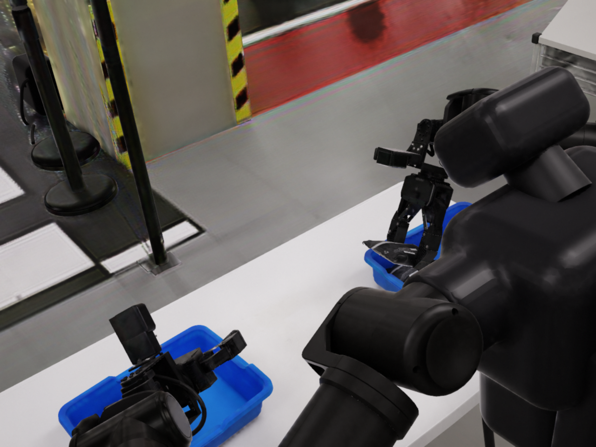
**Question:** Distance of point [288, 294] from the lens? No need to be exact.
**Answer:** 164 cm

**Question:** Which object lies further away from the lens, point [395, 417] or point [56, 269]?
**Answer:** point [56, 269]

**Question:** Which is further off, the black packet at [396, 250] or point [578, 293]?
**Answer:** the black packet at [396, 250]

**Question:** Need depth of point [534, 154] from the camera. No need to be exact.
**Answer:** 76 cm

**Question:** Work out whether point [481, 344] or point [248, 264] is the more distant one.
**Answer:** point [248, 264]

